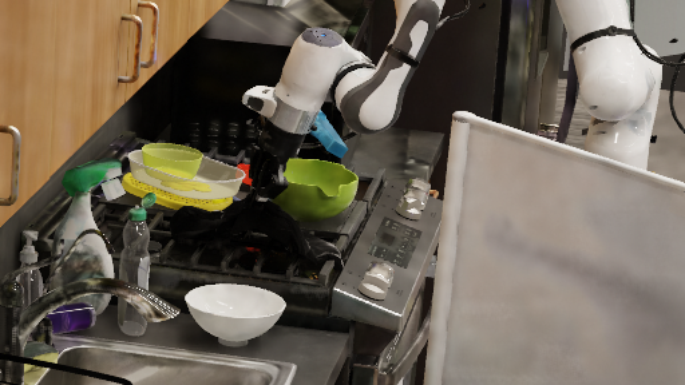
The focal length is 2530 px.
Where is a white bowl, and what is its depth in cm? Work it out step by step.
Location: (245, 321)
Endpoints: (192, 315), (279, 315)
Size in pixels = 279 - 192 = 87 px
Actual size ≈ 14.9 cm
Distance from the camera = focal length * actual size / size in pixels = 2530 * 14.9 / 87 = 433.3 cm
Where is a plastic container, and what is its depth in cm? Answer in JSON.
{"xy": [206, 183], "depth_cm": 475.6}
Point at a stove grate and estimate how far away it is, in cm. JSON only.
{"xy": [197, 254], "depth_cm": 453.0}
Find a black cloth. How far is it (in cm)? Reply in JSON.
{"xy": [182, 221], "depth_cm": 448.5}
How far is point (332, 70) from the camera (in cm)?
435.1
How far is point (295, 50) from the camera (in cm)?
434.7
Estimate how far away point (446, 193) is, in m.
3.977
